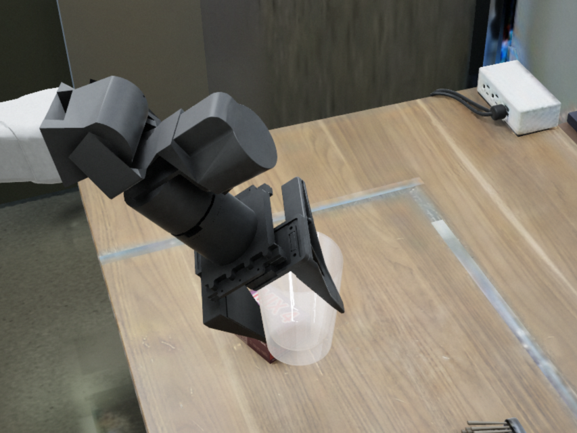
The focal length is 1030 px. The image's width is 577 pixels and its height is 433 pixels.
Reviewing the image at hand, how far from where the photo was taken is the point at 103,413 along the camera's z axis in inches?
91.12

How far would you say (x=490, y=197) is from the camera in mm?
1471

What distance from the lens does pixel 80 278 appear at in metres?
2.673

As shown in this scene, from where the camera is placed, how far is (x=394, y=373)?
1.215 m

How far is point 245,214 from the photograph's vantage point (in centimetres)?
86.5

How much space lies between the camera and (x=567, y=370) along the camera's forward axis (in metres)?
1.211

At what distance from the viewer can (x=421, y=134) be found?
1600 millimetres

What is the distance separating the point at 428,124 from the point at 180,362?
0.611m

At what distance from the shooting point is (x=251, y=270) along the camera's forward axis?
0.856 m

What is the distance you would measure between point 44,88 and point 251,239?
199.6 centimetres

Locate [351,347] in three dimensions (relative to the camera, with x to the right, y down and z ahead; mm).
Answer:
(77, 159, 1251)

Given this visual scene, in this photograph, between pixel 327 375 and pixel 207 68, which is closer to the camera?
pixel 327 375

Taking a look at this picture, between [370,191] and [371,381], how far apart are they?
366 millimetres

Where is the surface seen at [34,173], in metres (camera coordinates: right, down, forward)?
(-0.199, -0.034, 0.799)

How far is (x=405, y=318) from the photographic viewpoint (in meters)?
1.287

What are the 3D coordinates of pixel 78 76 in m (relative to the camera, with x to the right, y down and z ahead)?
(-0.551, -0.369, 2.687)

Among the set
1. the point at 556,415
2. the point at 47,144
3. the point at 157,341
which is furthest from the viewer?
the point at 157,341

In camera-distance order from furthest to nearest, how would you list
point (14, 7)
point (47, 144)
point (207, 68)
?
1. point (207, 68)
2. point (14, 7)
3. point (47, 144)

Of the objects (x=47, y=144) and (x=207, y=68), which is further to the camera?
(x=207, y=68)

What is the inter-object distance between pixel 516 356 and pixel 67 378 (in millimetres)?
1428

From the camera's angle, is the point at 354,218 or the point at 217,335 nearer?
the point at 217,335

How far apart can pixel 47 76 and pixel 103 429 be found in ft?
3.200

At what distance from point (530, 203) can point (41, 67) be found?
162.4 centimetres
